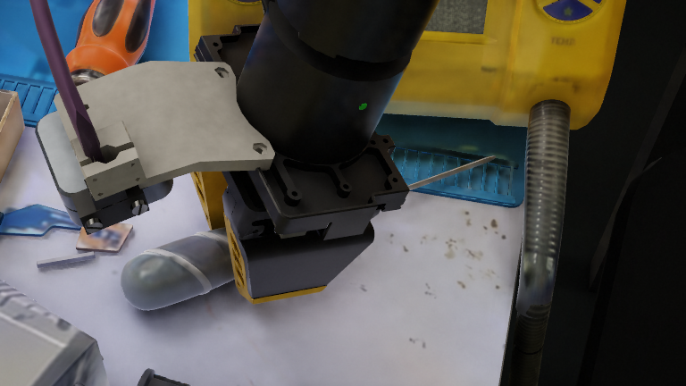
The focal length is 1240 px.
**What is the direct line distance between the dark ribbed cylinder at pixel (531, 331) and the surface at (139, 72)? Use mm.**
Approximately 217mm.

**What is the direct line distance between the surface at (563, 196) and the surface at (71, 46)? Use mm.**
Approximately 258mm.

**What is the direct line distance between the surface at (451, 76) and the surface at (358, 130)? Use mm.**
Approximately 106mm.

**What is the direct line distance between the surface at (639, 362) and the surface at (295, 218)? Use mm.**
Approximately 483mm.

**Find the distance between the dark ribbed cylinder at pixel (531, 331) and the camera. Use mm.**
I'd say 565mm.

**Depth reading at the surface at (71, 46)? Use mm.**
628mm.

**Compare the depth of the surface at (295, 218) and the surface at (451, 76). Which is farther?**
It would be the surface at (451, 76).

